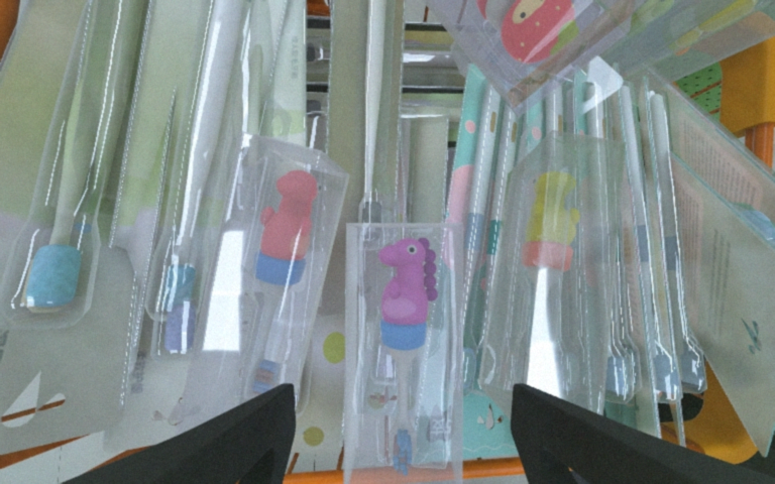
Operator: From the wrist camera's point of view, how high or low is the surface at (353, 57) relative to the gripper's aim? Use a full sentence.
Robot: In the end effector's frame, the surface at (353, 57)'s up/down displacement from the approach line is 136 mm up.
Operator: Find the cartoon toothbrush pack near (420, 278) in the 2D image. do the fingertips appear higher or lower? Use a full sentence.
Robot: In the 2D image, the fingertips appear lower than the cartoon toothbrush pack near (420, 278).
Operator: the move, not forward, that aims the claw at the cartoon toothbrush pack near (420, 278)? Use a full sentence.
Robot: To point right at the cartoon toothbrush pack near (420, 278), I need to shift 10 mm to the right and 21 mm up.
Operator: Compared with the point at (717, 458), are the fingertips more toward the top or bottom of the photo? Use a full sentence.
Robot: The fingertips are nearer the top of the photo than the point at (717, 458).
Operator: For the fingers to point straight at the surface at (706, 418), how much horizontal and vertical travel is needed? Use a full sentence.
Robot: The end effector points straight at the surface at (706, 418) after shifting 236 mm to the right and 111 mm down.
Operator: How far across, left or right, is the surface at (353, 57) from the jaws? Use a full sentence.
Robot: The left-right offset of the surface at (353, 57) with respect to the end effector is 24 mm to the left.
